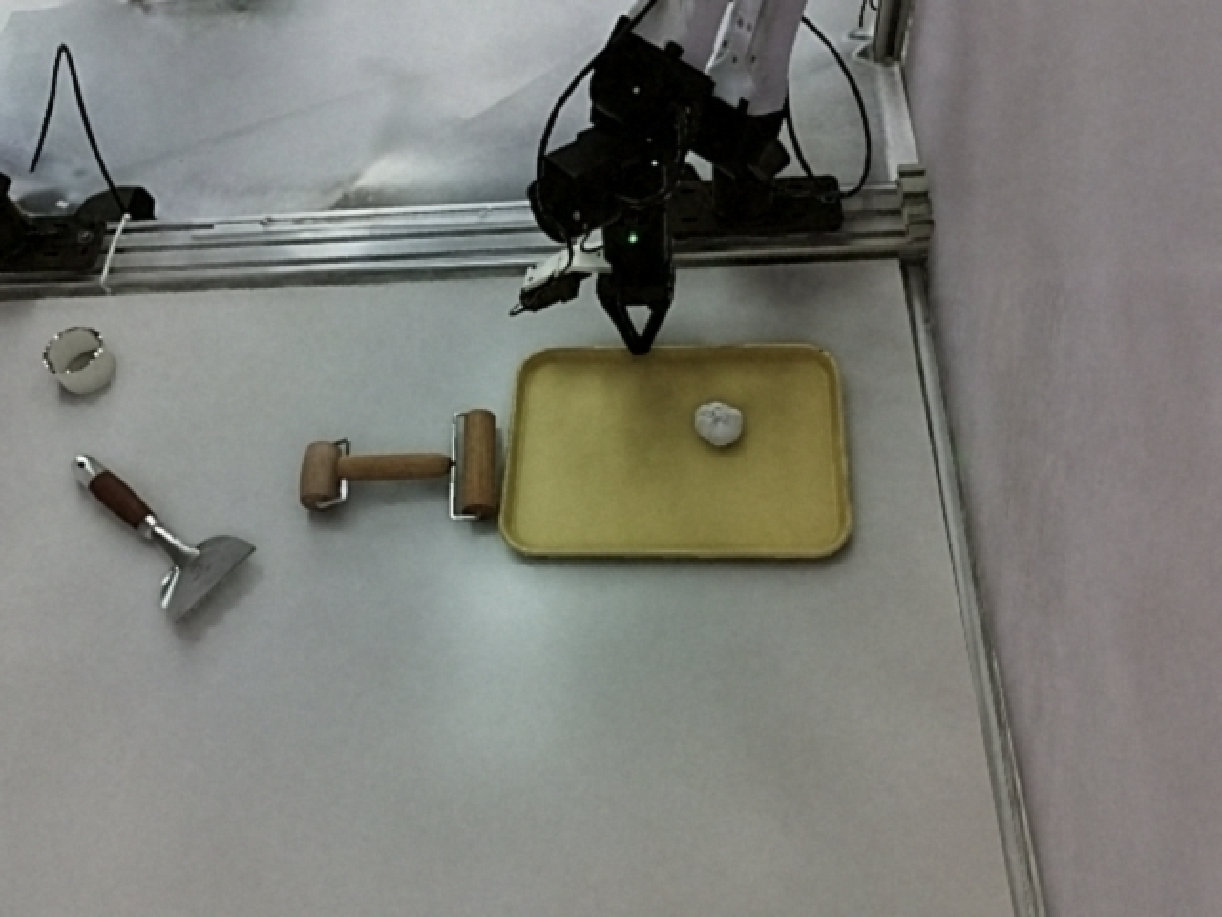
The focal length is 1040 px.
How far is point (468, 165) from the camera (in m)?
1.167
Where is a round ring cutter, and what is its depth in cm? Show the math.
Pixel: (71, 341)
Edge pixels: (57, 335), (105, 383)
Span in pixels = sqrt((105 - 57)^2 + (383 - 335)^2) = 68 px
True span: about 7.0 cm
Distance from the camera = focal length * true span / span in pixels = 1040 * 7.0 / 68 = 107.1 cm
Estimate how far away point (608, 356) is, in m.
1.004
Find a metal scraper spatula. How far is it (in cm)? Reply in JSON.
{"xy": [220, 560], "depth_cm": 91.5}
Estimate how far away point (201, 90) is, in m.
1.280
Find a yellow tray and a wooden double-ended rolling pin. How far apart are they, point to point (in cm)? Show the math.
Yellow tray: at (619, 438), depth: about 96.0 cm
Wooden double-ended rolling pin: at (321, 463), depth: about 93.6 cm
Difference in the image plane: about 27.0 cm
Depth difference = 96.0 - 93.6 = 2.4 cm
Total distance = sqrt(difference in the image plane^2 + depth difference^2) = sqrt(27.0^2 + 2.4^2) = 27.1 cm
